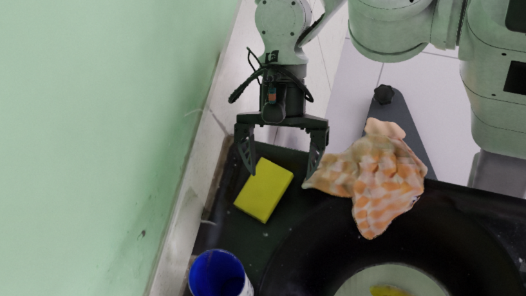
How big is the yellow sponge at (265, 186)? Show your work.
Actual size ~ 10.7 cm
Endpoints: (249, 214), (278, 165)
Size in pixels = sqrt((278 - 249)**2 + (214 - 165)**2) = 57 px
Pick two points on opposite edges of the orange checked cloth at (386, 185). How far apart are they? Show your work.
Actual size ~ 16.1 cm
Endpoints: (343, 151), (412, 206)
Size in pixels = sqrt((412 - 343)**2 + (206 - 151)**2) = 88 px
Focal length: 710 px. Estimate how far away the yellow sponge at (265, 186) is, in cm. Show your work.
Depth = focal length * actual size / size in pixels = 710 * 10.7 / 57 = 133.3 cm
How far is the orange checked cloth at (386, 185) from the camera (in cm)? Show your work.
Depth = focal length * actual size / size in pixels = 710 * 16.1 / 88 = 129.9 cm
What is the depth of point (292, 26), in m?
1.06
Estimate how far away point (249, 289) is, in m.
1.21
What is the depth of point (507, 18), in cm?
72.6
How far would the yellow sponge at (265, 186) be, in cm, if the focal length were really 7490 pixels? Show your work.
Depth = focal length * actual size / size in pixels = 7490 * 10.7 / 57 = 1406.0 cm
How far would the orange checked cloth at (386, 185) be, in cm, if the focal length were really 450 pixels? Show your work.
Depth = focal length * actual size / size in pixels = 450 * 16.1 / 88 = 82.3 cm
